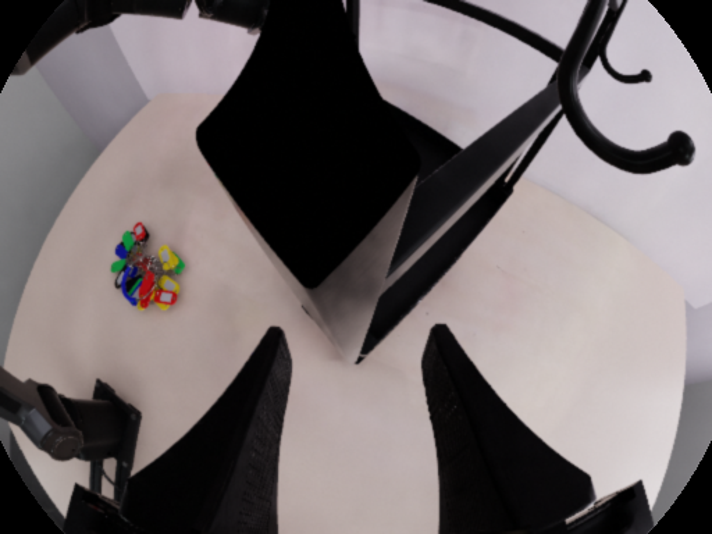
Based on this wrist cam shot, is pixel (409, 125) left of where the TCP is now? Write 1 for yes and 0 for no.
Answer: 0
Based on this wrist cam shot, is pixel (173, 262) left of where the TCP is now? Write 1 for yes and 0 for no.
Answer: 1
Based on this wrist cam shot, is pixel (420, 175) left of where the TCP is now? Write 1 for yes and 0 for no.
Answer: 0
